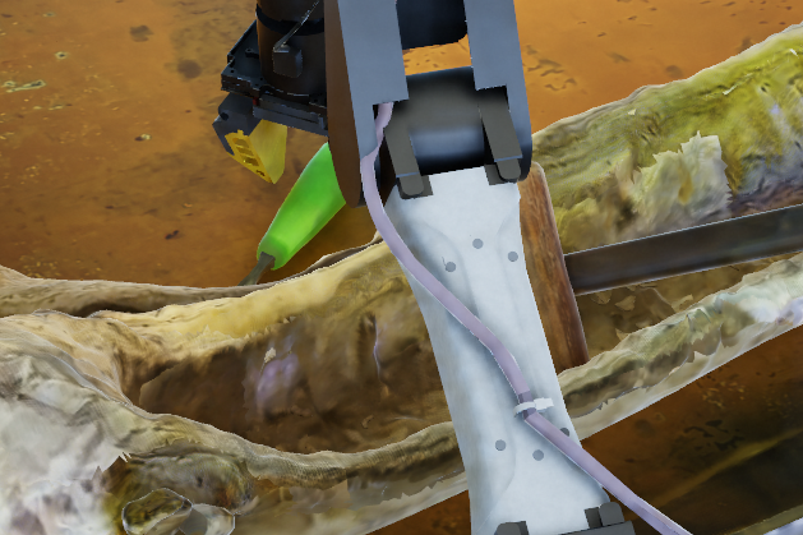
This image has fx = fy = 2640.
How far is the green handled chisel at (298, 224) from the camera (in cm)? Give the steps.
True span ≈ 2.8 cm
Edge pixels: (278, 212), (315, 235)
Apparent span = √((315 - 278)² + (235 - 212)²) = 44 px
Depth = focal length · true span / apparent span = 2640 · 2.8 / 44 = 168.0 cm
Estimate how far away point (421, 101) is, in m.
1.320
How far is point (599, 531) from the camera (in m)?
1.233
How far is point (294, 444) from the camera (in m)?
1.491
